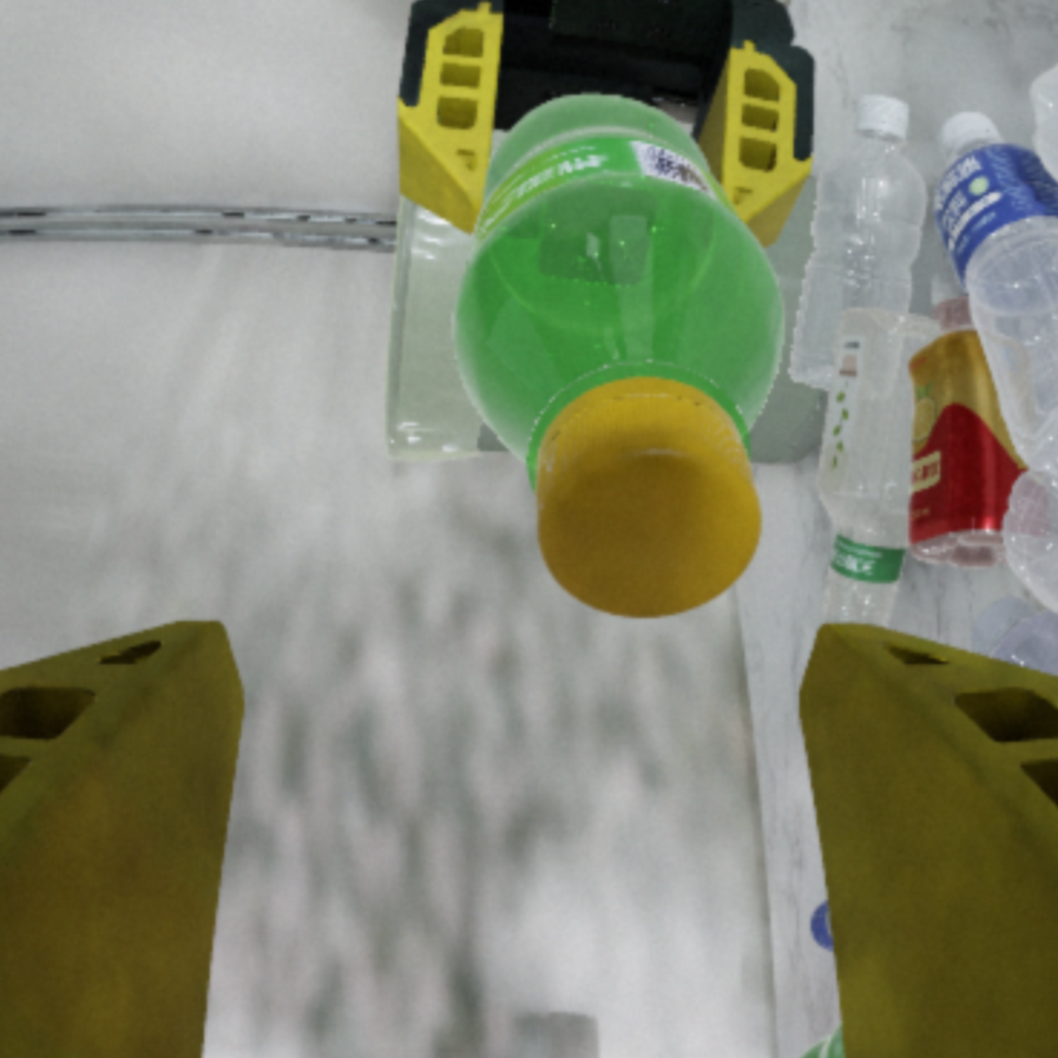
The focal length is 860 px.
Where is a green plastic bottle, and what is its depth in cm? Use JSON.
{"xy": [564, 263], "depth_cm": 12.8}
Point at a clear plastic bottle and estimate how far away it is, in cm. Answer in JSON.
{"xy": [852, 257], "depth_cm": 41.4}
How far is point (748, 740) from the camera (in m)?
0.64
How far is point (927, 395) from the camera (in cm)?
34.4
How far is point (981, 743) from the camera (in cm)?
6.2
